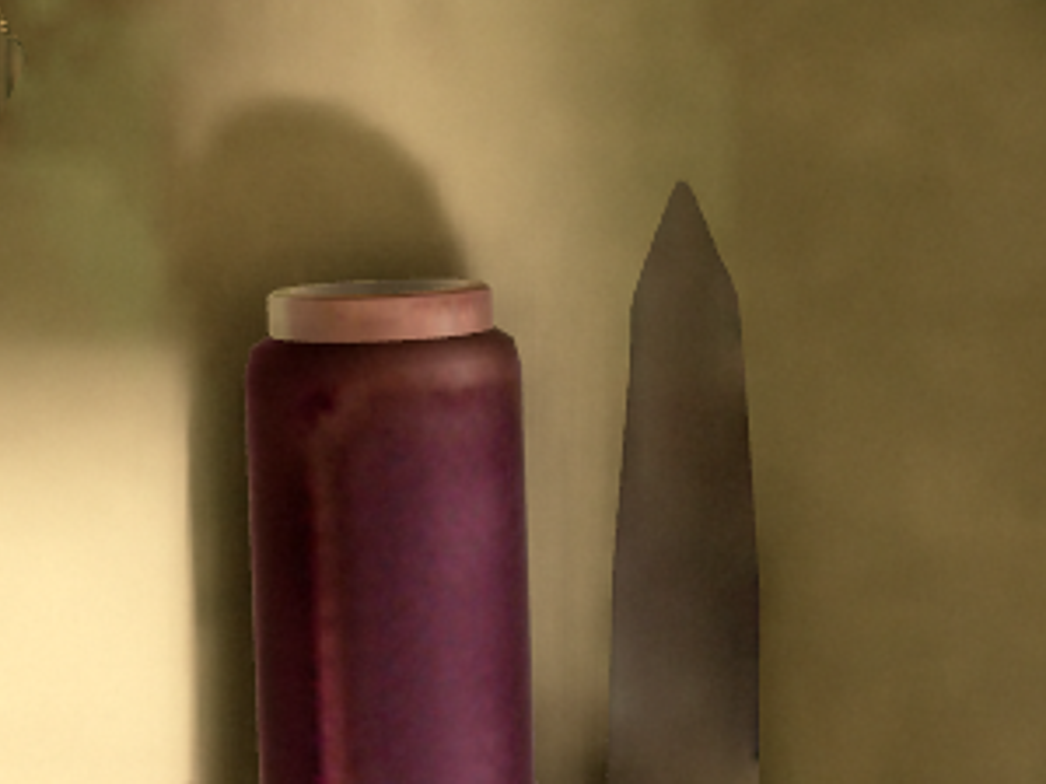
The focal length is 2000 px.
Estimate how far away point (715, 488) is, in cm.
15.1
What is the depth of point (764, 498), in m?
0.15
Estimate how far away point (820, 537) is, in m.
0.15
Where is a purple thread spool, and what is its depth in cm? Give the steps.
Pixel: (421, 512)
Edges: (252, 538), (527, 529)
Apparent size = sqrt((527 - 252)^2 + (538 - 529)^2) = 275 px
Real size: about 1.9 cm
Depth = focal length * real size / apparent size = 2000 * 1.9 / 275 = 13.8 cm
